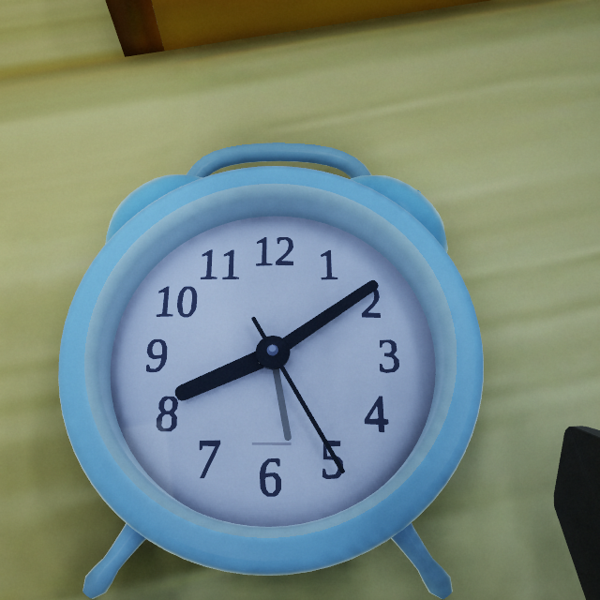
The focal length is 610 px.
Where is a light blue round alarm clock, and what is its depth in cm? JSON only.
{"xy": [268, 338], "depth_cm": 12.4}
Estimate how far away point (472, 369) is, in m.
0.120
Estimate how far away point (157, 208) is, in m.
0.134
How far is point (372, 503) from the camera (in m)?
0.110
